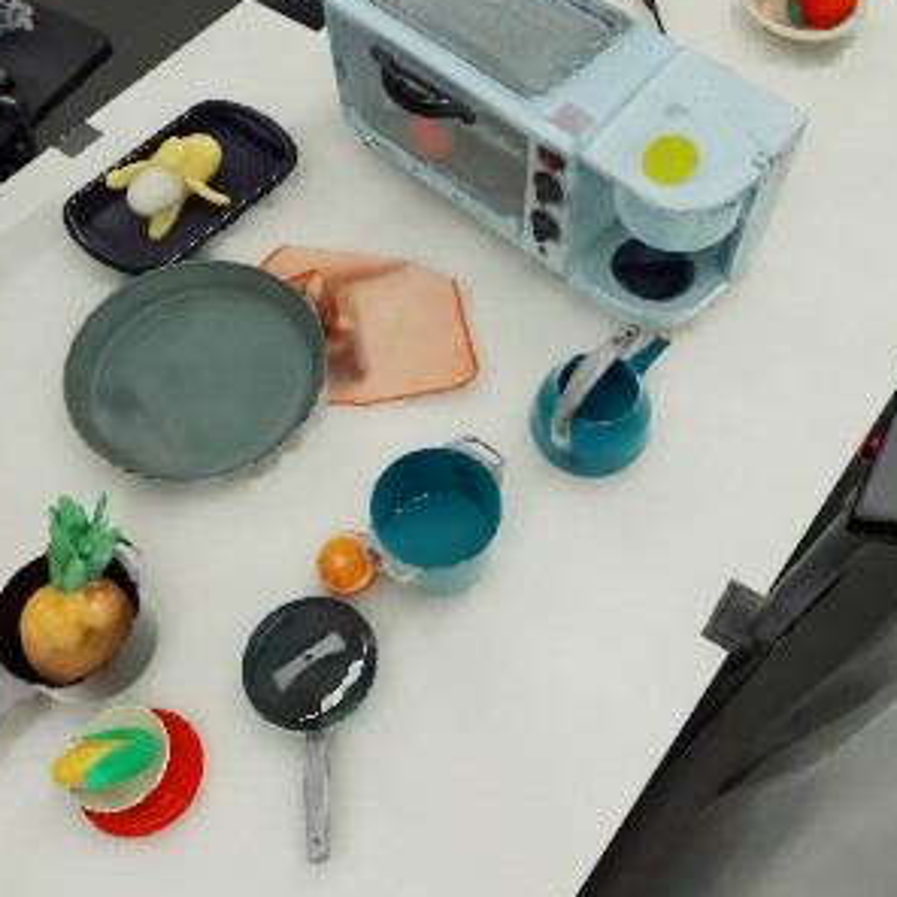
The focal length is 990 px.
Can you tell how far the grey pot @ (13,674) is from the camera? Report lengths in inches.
30.1
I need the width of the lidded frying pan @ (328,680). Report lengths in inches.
4.4
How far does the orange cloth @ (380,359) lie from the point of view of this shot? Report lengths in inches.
39.6
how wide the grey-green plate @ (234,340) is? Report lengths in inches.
9.9
